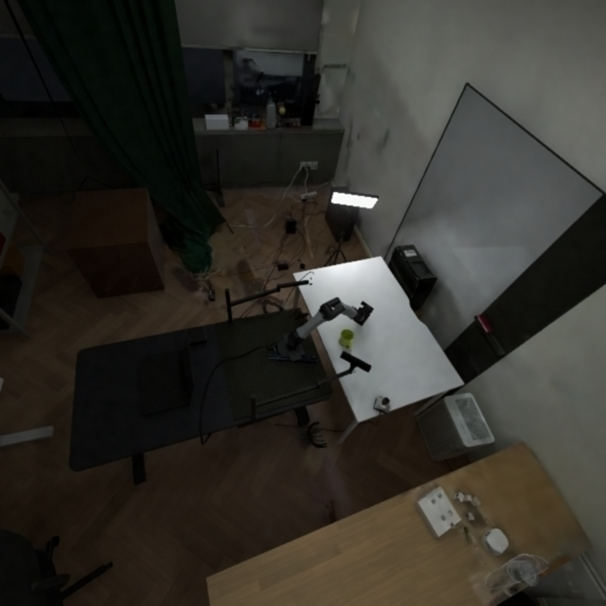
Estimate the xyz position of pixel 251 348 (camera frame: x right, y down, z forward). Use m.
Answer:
(-0.330, 0.293, 2.055)

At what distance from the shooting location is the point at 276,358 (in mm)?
2005

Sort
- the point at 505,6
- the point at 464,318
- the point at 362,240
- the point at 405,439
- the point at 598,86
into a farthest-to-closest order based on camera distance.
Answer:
the point at 362,240 → the point at 405,439 → the point at 464,318 → the point at 505,6 → the point at 598,86

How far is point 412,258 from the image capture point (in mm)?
2648

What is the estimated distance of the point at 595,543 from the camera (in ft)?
5.576

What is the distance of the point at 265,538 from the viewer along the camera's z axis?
2106mm

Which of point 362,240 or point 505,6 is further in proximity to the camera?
point 362,240

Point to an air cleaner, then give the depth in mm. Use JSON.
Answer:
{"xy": [444, 424], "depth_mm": 2315}

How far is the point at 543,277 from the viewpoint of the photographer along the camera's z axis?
1791 mm

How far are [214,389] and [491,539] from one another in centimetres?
164.6

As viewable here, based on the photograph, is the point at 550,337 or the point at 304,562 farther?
the point at 550,337

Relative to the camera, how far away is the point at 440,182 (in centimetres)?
245.3

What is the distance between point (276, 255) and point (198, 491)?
2344 millimetres

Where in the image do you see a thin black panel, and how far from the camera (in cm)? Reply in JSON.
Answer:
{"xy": [169, 387], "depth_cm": 183.4}

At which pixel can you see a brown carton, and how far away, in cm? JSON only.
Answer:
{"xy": [128, 247], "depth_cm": 263.4}

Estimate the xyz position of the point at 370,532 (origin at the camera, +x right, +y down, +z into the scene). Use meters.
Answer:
(0.342, 1.159, 1.623)

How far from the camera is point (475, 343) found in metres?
2.342

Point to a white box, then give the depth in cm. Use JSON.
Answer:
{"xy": [436, 521], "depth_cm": 164.1}

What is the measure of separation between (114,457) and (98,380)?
454mm

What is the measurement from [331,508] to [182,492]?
1035 mm

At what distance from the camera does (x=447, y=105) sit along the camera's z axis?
2.299 meters
